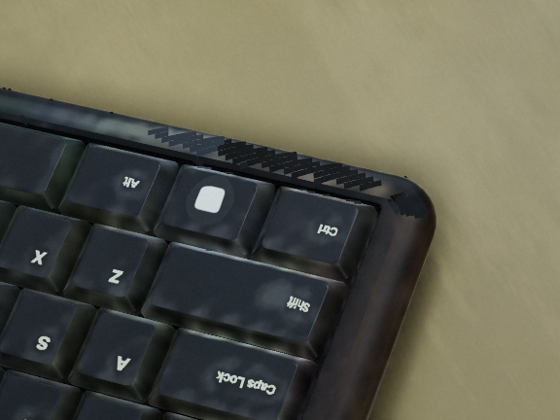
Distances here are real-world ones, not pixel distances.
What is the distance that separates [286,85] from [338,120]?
0.053 feet

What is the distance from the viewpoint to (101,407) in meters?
0.472

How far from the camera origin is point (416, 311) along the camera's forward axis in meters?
0.490

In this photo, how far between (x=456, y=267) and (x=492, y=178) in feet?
0.073

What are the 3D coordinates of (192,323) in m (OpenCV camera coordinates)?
(-0.018, 0.024, 0.480)

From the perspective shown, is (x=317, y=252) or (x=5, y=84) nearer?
(x=317, y=252)

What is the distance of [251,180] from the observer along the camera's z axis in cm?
49.3

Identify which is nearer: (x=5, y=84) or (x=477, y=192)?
(x=477, y=192)

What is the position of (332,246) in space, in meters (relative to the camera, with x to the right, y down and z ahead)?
(0.011, 0.008, 0.479)

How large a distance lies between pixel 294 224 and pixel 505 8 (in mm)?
75

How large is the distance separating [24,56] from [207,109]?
0.050 m

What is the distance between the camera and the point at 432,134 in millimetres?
506

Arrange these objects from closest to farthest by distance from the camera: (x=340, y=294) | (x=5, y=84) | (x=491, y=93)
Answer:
(x=340, y=294) → (x=491, y=93) → (x=5, y=84)

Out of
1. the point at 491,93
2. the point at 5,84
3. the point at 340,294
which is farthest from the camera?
the point at 5,84

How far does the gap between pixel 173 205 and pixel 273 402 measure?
0.054 meters

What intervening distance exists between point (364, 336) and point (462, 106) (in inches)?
2.60

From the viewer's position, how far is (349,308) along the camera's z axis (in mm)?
474

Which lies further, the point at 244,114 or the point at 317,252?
the point at 244,114

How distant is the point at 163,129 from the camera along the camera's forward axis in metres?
0.507

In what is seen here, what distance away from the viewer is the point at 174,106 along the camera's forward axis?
526 millimetres

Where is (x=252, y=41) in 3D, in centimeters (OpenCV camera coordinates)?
(-0.6, -3.9, 52.8)

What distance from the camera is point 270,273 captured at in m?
0.479

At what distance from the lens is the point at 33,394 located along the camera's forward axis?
478 millimetres
